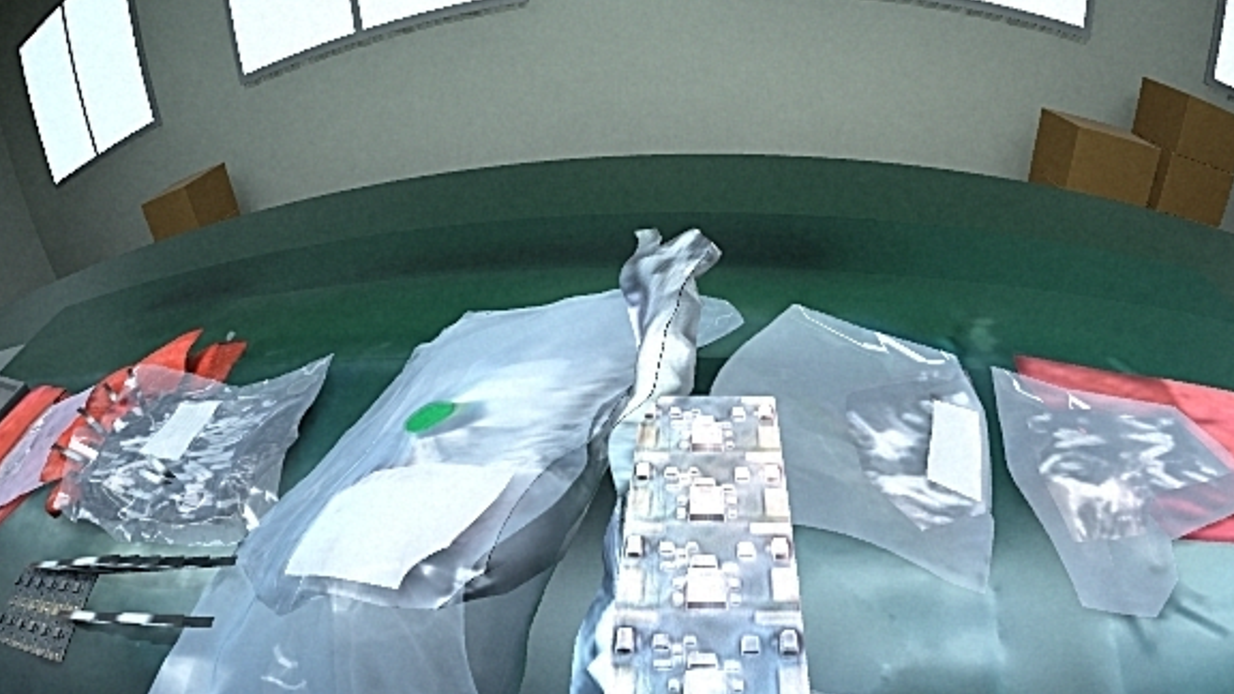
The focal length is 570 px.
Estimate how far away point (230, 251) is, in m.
0.614
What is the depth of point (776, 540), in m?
0.118
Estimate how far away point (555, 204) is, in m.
0.577
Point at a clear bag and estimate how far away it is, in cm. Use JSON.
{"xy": [905, 442], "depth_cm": 28.0}
